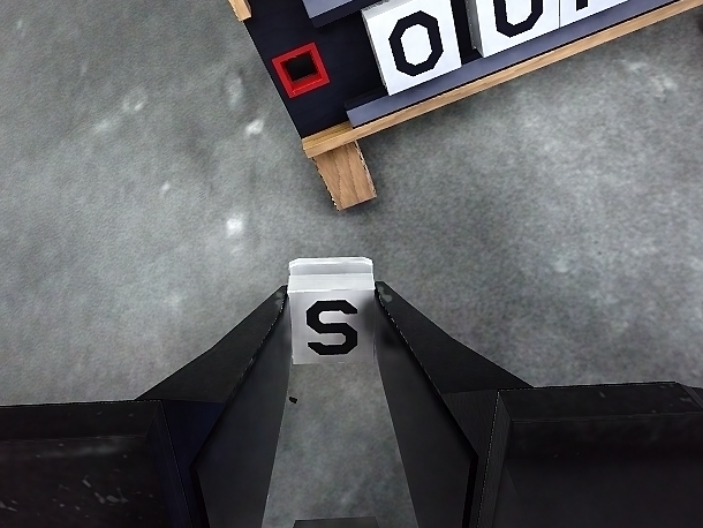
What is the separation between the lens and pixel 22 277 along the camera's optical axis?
230mm

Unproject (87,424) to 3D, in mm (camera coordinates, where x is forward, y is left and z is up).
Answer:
(54, 28, -17)

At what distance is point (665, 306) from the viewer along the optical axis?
0.533ft

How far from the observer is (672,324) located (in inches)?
6.31

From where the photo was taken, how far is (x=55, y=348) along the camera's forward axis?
21.3 cm

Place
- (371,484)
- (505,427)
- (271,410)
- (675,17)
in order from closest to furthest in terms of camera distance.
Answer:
(505,427)
(271,410)
(371,484)
(675,17)

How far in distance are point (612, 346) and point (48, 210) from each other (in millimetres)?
246

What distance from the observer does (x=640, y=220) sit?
0.173 meters

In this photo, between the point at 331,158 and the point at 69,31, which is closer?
the point at 331,158

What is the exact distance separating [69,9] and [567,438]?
33.4 cm

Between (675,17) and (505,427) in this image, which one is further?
(675,17)

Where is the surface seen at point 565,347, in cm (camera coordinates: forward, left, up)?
(16.6, -7.0, -2.7)

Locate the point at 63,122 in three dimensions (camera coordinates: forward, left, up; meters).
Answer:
(0.255, 0.146, 0.072)

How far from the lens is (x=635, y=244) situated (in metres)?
0.171

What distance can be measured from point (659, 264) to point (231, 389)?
0.490 feet

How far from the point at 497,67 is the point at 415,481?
0.118 m

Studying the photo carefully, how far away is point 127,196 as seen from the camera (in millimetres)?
230

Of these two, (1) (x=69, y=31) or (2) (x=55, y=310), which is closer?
(2) (x=55, y=310)

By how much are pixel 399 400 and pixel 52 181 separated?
220mm

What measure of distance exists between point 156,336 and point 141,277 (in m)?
0.028

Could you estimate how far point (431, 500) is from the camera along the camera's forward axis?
0.088m

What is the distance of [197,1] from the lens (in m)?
0.260

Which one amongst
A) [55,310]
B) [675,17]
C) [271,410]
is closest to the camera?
[271,410]
